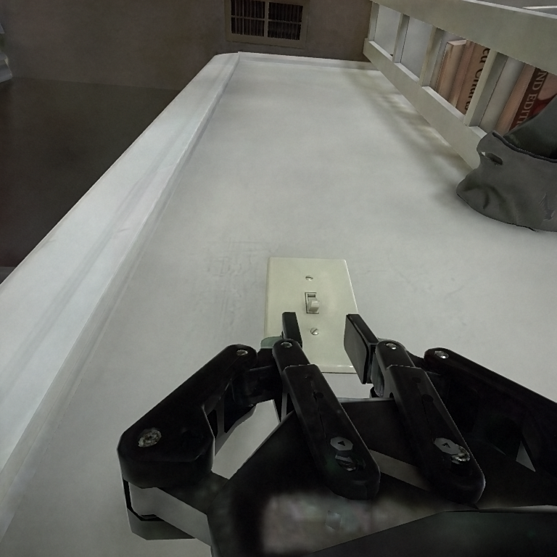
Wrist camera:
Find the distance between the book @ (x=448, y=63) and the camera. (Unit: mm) 594 mm
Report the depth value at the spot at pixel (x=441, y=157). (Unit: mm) 528 mm
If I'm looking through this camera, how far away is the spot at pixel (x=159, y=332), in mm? 229 mm
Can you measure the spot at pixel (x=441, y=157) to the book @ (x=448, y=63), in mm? 229 mm
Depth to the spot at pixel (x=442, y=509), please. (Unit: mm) 61 mm
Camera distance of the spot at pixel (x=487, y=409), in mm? 103 mm
